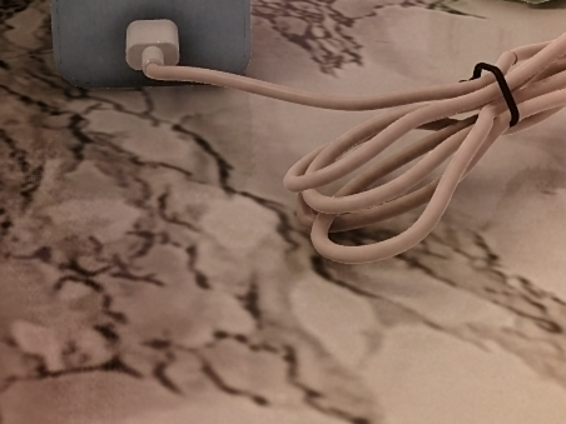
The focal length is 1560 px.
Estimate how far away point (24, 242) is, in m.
0.271
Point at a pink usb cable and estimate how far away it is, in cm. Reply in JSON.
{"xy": [237, 83], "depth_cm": 29.8}
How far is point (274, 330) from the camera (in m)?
0.244
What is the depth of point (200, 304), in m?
0.252
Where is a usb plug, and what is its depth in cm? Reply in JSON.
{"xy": [148, 39], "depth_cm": 32.2}
